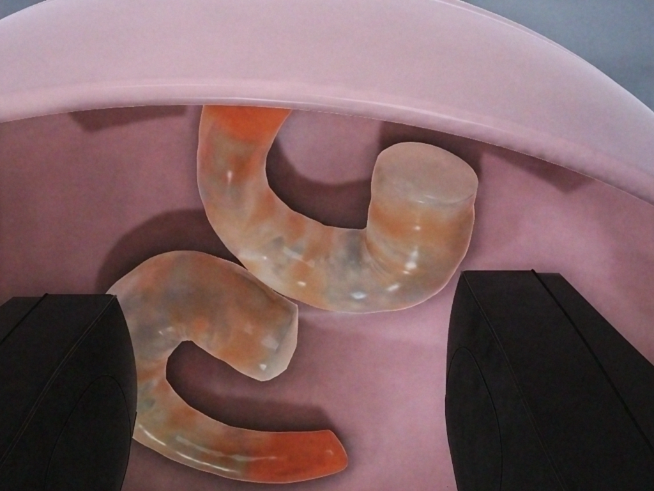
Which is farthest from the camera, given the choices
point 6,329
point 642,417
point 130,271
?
point 130,271

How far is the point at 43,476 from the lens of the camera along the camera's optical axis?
7.4 cm

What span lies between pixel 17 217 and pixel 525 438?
3.49 inches

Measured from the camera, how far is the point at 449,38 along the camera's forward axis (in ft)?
0.200

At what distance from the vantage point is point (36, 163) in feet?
0.384

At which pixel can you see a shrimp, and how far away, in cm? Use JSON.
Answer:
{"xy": [221, 319], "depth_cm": 13.0}

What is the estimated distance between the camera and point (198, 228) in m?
0.136

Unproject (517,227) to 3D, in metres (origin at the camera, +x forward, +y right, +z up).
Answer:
(0.127, 0.031, 0.003)

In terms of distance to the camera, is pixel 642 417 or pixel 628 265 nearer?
pixel 642 417

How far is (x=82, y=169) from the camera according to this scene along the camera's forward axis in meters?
0.122

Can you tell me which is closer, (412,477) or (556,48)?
(556,48)

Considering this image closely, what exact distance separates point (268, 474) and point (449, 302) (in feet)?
0.157

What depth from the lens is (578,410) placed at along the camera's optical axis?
2.71 inches

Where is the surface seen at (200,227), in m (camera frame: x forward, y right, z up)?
(0.136, -0.022, 0.003)

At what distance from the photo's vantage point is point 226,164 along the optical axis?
0.109 metres

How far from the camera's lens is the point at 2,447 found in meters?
0.068

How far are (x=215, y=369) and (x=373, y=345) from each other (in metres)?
0.032

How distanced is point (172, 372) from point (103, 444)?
0.222ft
